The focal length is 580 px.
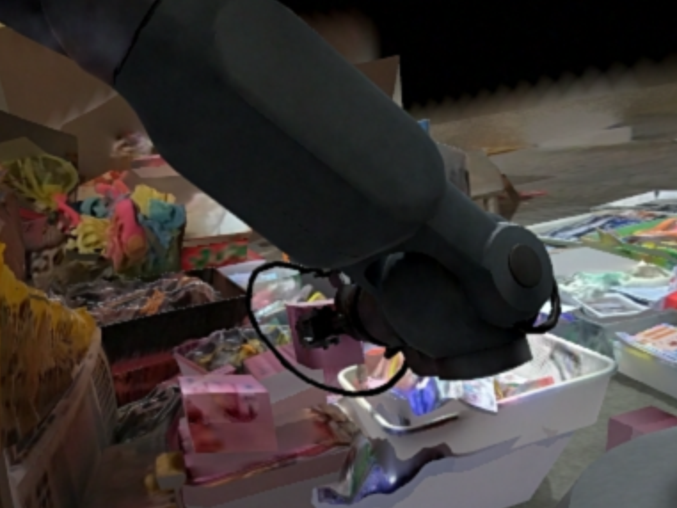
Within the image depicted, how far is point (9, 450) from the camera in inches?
16.68

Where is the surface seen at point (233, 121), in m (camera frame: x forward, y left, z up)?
(0.303, 0.055, 0.066)

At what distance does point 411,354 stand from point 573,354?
14.77 inches

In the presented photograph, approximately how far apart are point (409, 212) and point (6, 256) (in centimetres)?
83.0

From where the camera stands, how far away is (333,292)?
1457 millimetres

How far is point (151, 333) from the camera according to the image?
38.39 inches

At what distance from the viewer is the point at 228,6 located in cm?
30.3

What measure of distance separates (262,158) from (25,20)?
0.16m

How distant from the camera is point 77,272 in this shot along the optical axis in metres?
1.33

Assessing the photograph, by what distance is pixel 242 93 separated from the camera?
295 millimetres

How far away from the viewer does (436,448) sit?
641 millimetres

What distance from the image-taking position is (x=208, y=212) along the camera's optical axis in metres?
1.69

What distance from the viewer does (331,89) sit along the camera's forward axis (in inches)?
12.76

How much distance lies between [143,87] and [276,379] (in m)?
0.49

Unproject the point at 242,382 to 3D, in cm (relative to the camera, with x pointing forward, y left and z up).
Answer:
(64.9, 10.9, -14.8)

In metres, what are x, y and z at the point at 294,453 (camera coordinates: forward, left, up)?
(0.636, 0.049, -0.225)

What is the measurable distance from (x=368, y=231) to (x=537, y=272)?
0.353 feet
